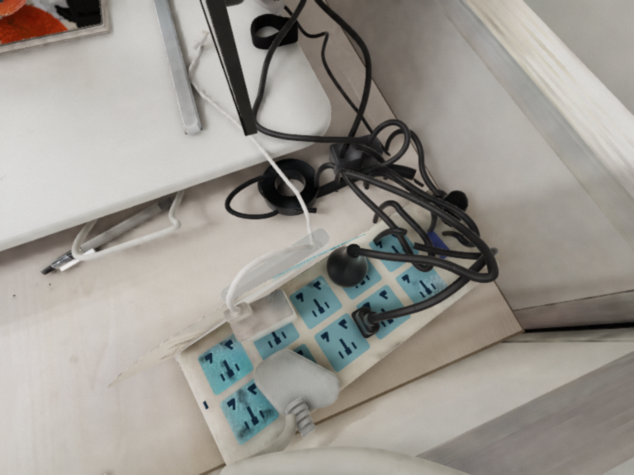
Seen from the camera, of pixel (596, 287) and pixel (376, 32) the further one is pixel (376, 32).
From the look of it, the grey plug at (286, 371) is 0.21 meters from the camera.
The camera sees pixel (427, 178) at a depth of 0.28 meters.
